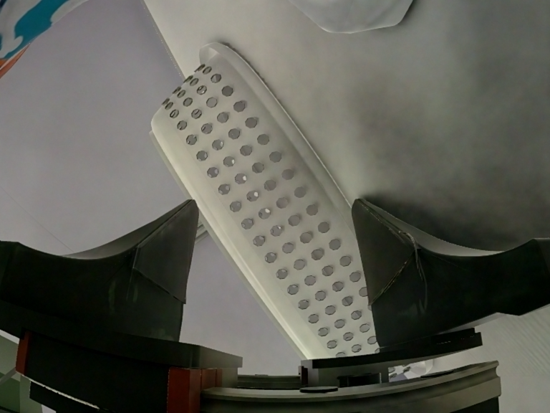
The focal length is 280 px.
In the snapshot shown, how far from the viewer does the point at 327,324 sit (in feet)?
0.627

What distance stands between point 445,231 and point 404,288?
0.093ft

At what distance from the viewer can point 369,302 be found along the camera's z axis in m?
0.126

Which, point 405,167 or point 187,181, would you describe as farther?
point 187,181

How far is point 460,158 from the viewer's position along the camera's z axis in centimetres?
6.9

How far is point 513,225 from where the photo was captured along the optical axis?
2.40 inches

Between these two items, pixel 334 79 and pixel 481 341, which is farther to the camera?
pixel 334 79

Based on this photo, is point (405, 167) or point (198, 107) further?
point (198, 107)

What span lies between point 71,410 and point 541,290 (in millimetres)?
82

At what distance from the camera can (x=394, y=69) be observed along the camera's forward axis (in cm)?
7.1

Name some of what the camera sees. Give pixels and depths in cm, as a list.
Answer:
- white plastic basket (284, 135): 17.7 cm

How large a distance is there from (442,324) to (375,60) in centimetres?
8.1

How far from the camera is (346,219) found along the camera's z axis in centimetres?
16.9

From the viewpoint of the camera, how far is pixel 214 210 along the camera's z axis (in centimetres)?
19.0

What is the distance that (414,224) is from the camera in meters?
0.115

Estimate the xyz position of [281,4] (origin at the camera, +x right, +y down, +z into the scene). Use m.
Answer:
(0.002, -0.083, 0.095)

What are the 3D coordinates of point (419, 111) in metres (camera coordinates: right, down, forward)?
(0.044, -0.029, 0.074)

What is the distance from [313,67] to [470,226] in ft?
0.290
